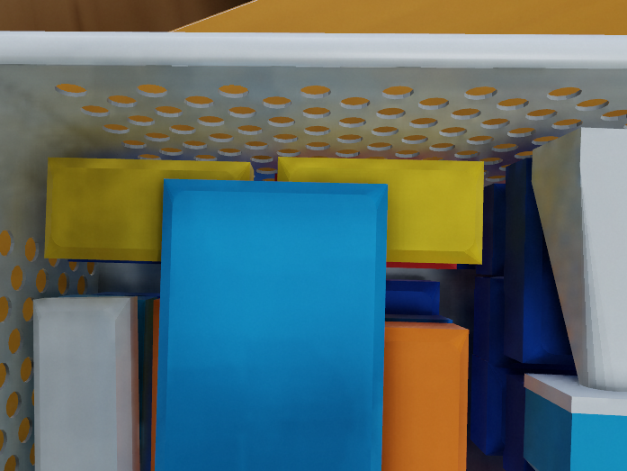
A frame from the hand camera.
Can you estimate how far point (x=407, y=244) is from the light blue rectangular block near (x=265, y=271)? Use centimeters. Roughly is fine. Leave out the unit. 5
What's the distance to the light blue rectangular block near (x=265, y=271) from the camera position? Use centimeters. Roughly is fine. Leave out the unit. 18
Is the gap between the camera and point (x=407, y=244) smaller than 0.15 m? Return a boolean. False
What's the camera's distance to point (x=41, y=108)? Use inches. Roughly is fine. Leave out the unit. 7
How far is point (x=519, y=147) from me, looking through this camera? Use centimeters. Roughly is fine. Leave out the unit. 21
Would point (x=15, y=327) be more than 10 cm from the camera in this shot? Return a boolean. True
